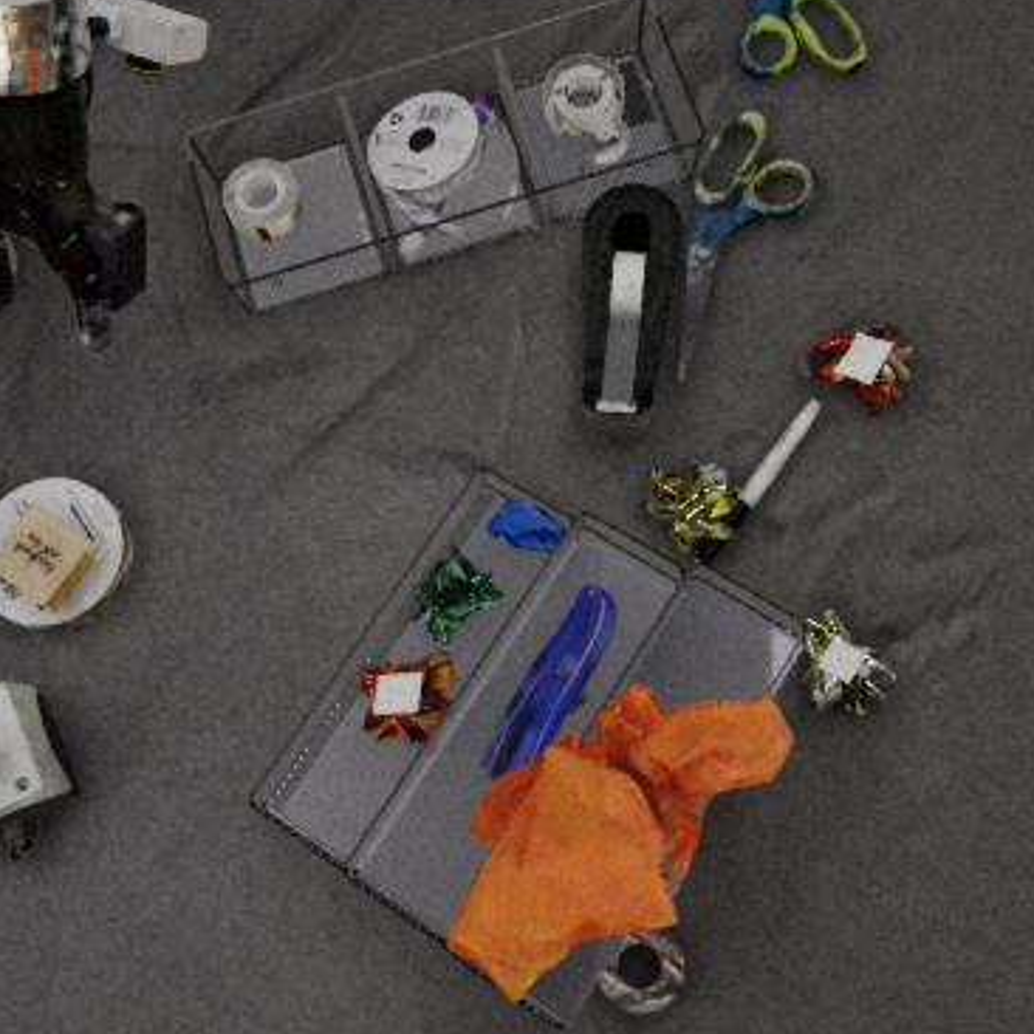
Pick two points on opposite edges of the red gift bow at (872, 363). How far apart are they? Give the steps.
Actual size ~ 5.6 cm
Edges: (825, 336), (901, 381)
Apparent size = sqrt((901 - 825)**2 + (381 - 336)**2) = 88 px
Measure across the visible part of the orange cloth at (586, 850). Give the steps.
Actual size ~ 21.2 cm
Edges: (448, 946), (782, 716)
Apparent size = sqrt((782 - 448)**2 + (946 - 716)**2) = 406 px
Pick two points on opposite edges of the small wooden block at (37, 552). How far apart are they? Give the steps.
Actual size ~ 5.5 cm
Edges: (8, 532), (79, 582)
Apparent size = sqrt((79 - 8)**2 + (582 - 532)**2) = 87 px
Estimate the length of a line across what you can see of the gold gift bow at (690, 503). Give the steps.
Actual size ~ 5.9 cm
Edges: (652, 514), (739, 491)
Apparent size = sqrt((739 - 652)**2 + (514 - 491)**2) = 90 px
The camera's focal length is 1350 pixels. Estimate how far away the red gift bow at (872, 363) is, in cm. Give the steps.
Distance = focal length * actual size / apparent size = 1350 * 5.6 / 88 = 85.9 cm
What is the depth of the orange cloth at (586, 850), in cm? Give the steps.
Distance = focal length * actual size / apparent size = 1350 * 21.2 / 406 = 70.5 cm
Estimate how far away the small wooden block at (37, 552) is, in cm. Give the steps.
Distance = focal length * actual size / apparent size = 1350 * 5.5 / 87 = 85.3 cm
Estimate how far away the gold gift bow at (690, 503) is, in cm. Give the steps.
Distance = focal length * actual size / apparent size = 1350 * 5.9 / 90 = 88.5 cm
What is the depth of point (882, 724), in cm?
82.2
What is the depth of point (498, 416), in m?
0.90
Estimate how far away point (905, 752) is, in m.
0.81
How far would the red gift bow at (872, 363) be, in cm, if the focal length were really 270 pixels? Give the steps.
Distance = focal length * actual size / apparent size = 270 * 5.6 / 88 = 17.2 cm
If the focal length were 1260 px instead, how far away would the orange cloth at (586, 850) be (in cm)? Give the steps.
Distance = focal length * actual size / apparent size = 1260 * 21.2 / 406 = 65.8 cm
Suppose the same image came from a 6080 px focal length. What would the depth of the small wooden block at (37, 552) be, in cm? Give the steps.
Distance = focal length * actual size / apparent size = 6080 * 5.5 / 87 = 384.4 cm
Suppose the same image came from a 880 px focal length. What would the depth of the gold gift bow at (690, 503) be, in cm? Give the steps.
Distance = focal length * actual size / apparent size = 880 * 5.9 / 90 = 57.7 cm
